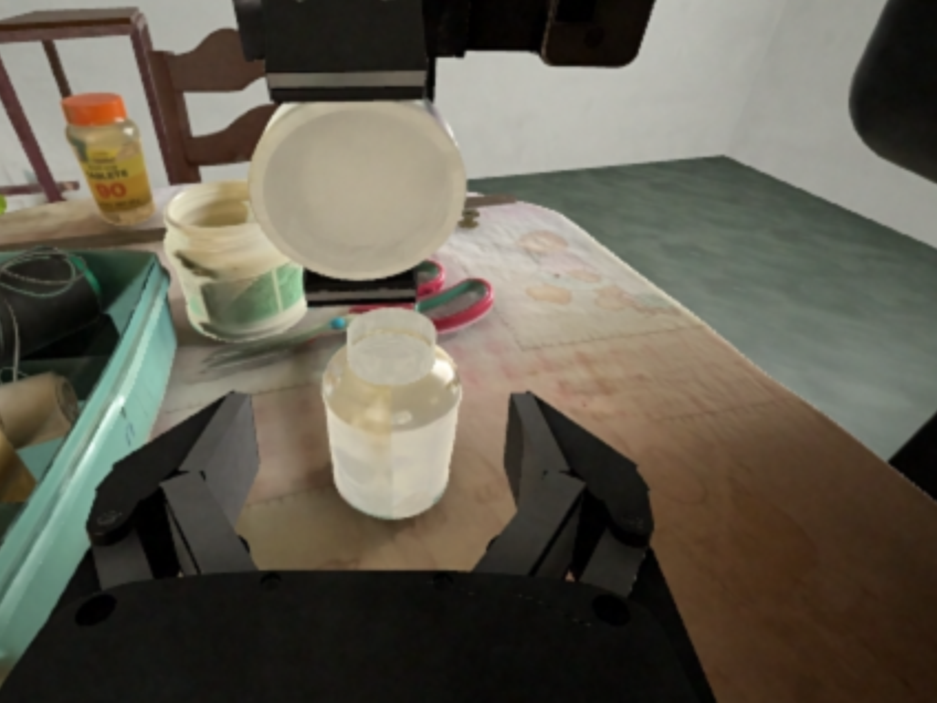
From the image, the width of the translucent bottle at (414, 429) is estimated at 0.054 meters.
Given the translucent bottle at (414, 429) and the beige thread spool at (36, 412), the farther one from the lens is the beige thread spool.
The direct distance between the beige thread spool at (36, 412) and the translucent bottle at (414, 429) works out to 0.196 meters.
